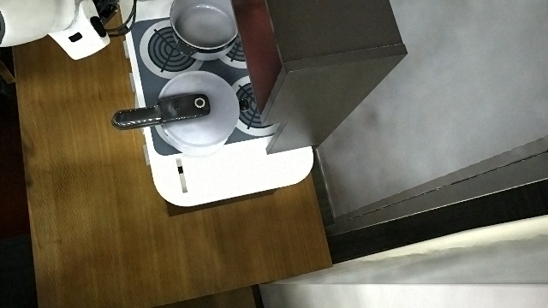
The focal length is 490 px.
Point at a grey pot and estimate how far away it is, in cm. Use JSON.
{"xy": [193, 112], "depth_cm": 76.3}
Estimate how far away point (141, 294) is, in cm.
126.5
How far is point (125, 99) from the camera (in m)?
1.388
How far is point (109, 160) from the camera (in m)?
1.337
